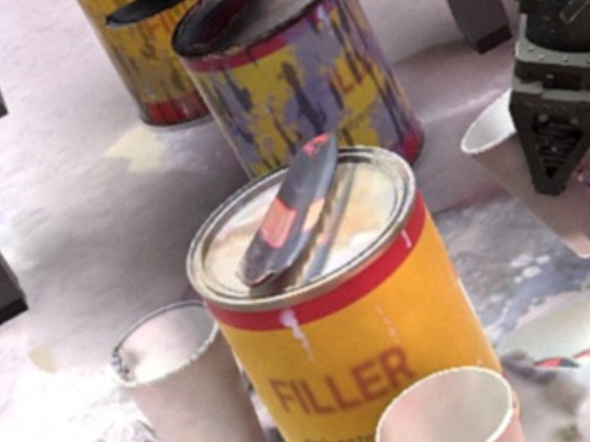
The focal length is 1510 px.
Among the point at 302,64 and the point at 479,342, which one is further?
the point at 302,64

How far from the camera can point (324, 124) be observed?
1.346 m

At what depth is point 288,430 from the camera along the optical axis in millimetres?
1017

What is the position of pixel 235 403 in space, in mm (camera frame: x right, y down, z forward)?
(-44, 135, 1111)

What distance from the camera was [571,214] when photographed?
3.495 ft

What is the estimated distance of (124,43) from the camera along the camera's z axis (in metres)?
1.669

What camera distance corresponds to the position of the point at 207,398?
108.9 centimetres

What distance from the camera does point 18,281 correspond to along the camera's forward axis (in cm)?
152.5

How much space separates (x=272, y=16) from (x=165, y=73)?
36.9cm

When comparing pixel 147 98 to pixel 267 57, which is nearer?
pixel 267 57

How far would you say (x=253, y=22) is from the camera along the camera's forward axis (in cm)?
134.0

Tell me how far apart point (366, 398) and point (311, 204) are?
0.136 m

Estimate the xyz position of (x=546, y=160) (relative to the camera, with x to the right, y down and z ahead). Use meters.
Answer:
(0.174, -0.042, 1.041)

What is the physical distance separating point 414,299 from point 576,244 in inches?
7.22

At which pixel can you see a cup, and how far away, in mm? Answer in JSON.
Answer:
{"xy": [454, 416], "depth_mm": 951}

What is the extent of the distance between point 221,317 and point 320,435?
104 mm

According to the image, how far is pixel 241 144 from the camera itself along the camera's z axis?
4.520 ft

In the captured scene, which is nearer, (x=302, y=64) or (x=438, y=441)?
(x=438, y=441)
